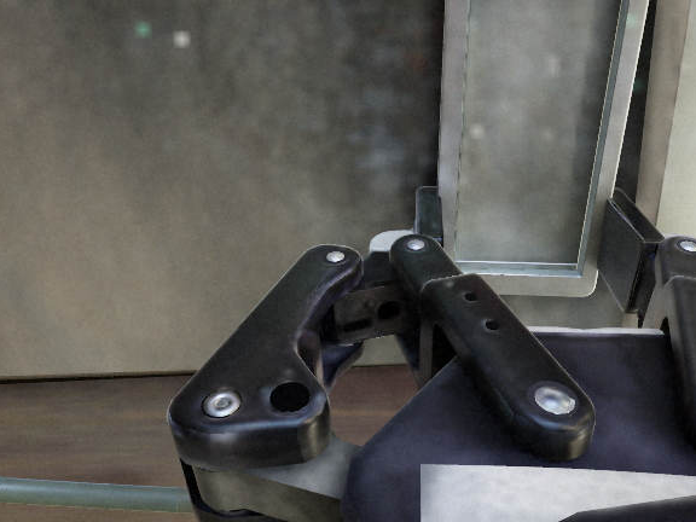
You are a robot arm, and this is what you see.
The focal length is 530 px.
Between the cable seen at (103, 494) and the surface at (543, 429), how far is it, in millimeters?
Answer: roughly 197 millimetres
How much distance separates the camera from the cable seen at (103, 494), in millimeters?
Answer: roughly 210 millimetres
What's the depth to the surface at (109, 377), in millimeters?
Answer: roughly 238 millimetres
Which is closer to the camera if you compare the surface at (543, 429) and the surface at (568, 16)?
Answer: the surface at (543, 429)
